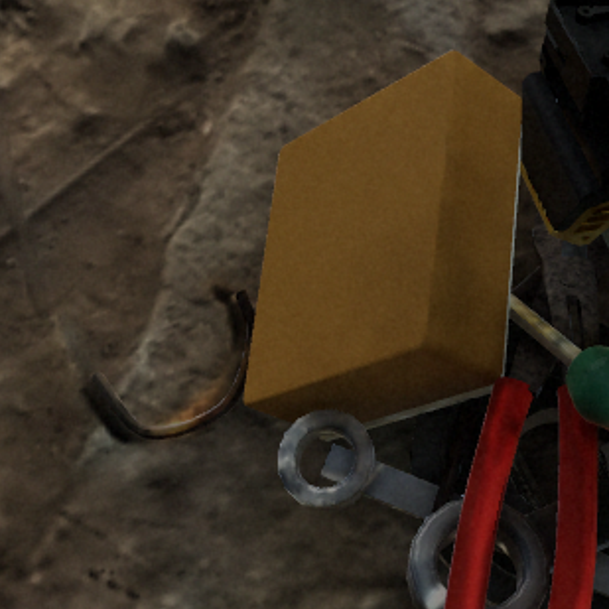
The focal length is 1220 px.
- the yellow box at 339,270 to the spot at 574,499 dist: 5.2 inches
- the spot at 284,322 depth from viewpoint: 20.6 inches
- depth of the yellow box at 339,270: 20.1 inches
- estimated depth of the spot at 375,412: 20.8 inches
